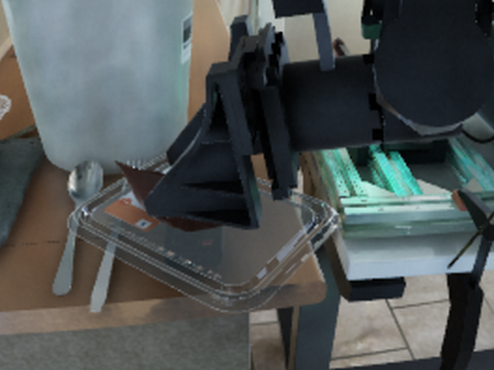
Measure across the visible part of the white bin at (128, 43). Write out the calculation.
Physical size: about 16.4 cm
Edges: (20, 67), (188, 76)
Size in the image = sqrt((188 - 20)^2 + (76 - 67)^2) = 168 px
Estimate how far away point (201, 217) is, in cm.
35.5
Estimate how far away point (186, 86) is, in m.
0.565
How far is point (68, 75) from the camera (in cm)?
48.0
